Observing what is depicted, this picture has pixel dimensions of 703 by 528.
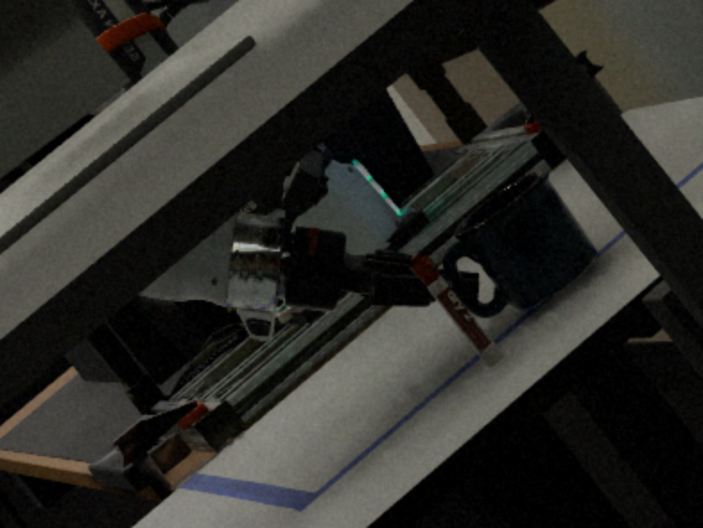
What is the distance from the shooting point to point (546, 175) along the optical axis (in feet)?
12.11

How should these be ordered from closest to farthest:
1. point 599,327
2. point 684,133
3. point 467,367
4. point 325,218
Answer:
point 599,327, point 467,367, point 684,133, point 325,218

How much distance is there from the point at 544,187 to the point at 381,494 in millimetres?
374

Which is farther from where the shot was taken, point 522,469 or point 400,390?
point 522,469

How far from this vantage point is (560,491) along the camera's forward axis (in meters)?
4.27

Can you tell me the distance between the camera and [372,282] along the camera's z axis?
144.31 inches

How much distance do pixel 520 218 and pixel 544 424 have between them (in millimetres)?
637

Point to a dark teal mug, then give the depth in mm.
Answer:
[526, 248], 3668 mm

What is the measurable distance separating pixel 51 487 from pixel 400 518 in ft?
5.91

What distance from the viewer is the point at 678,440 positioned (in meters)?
3.83

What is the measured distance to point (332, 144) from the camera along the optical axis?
4.45 metres

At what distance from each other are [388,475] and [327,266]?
0.26 m

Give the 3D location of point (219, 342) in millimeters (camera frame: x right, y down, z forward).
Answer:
(-144, 85, 4403)

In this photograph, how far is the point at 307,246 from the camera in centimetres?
369.3

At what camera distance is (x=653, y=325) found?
357.5 cm

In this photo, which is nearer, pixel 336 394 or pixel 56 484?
pixel 336 394

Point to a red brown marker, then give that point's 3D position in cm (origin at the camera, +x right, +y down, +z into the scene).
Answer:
(451, 300), at (8.9, 3.3, 359.6)

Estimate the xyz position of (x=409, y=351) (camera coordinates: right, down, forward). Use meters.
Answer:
(0.057, 0.085, 3.929)

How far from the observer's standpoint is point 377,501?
3.45m
